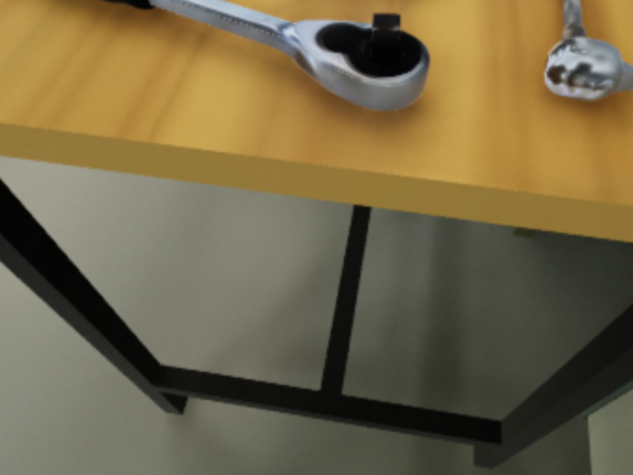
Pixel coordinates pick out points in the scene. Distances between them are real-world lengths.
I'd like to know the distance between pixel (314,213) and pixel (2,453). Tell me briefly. About 666 millimeters apart.
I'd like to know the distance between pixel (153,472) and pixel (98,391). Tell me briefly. About 170 millimeters apart.
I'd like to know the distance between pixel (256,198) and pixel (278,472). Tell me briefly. About 538 millimeters apart.
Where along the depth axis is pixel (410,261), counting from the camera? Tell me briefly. 1025 millimeters.
